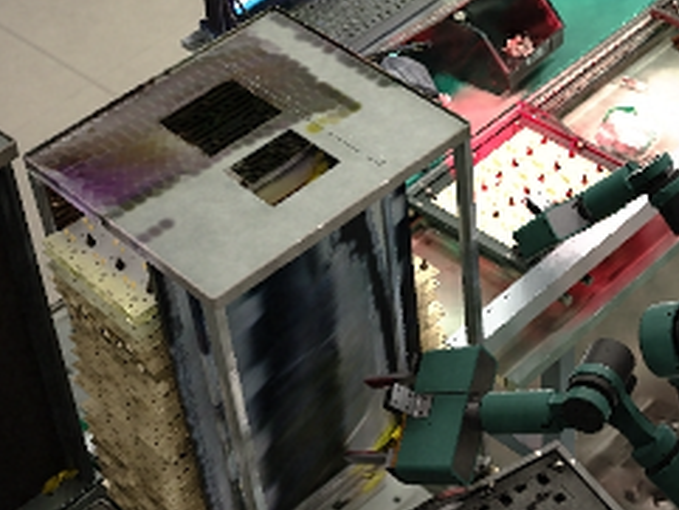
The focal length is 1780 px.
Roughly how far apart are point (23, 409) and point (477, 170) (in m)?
0.80

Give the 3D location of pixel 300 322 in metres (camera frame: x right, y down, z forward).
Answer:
(-0.044, 0.077, 2.015)

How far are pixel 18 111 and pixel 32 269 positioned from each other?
2097mm

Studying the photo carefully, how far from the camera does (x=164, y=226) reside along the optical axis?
1799mm

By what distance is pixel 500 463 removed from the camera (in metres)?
3.18

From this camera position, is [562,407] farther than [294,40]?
No

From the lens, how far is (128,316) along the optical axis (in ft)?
6.09

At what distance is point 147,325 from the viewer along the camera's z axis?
6.142 feet

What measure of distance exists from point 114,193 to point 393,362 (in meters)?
0.49

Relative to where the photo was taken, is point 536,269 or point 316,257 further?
point 536,269

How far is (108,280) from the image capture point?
6.164 feet

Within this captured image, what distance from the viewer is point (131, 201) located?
183.2 centimetres

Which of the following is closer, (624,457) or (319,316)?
(319,316)

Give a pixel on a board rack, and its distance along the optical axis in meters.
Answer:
[300,288], 1.985 meters

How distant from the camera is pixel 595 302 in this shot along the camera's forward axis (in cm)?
254.6

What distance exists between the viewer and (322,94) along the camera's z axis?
6.330 feet

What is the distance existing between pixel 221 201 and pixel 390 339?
0.42 meters

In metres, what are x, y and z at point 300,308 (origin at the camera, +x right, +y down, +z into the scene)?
(-0.044, 0.060, 2.002)
